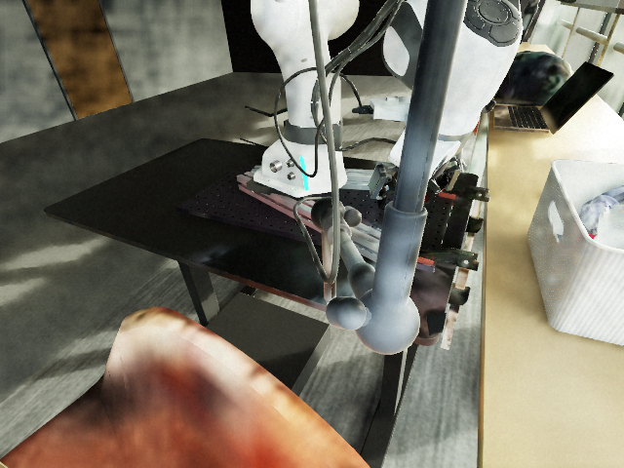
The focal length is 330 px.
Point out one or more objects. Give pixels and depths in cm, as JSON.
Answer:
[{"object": "laptop", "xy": [554, 109], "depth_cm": 125.8}]

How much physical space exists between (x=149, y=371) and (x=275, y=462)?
260mm

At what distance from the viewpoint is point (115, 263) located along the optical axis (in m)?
1.892

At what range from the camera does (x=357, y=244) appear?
24.71 inches

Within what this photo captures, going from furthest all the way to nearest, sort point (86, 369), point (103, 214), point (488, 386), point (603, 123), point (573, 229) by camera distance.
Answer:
point (86, 369) > point (603, 123) > point (103, 214) > point (573, 229) > point (488, 386)

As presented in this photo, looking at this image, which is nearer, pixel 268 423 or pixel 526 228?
pixel 268 423

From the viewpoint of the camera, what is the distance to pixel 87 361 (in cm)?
136.7

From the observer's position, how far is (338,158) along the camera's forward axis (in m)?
0.721

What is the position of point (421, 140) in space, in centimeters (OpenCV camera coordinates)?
(4.6, -3.9, 14.0)

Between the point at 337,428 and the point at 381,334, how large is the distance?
1.106 m

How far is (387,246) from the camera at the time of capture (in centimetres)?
16.3

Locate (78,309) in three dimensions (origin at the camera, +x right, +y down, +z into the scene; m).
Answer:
(-1.131, 0.366, 1.610)

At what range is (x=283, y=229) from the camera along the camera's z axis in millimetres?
706

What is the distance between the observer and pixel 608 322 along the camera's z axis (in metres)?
0.452

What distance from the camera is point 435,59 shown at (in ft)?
0.414

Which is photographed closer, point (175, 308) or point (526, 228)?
point (526, 228)

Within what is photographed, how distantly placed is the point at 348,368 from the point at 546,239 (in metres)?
0.919

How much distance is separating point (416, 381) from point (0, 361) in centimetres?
169.3
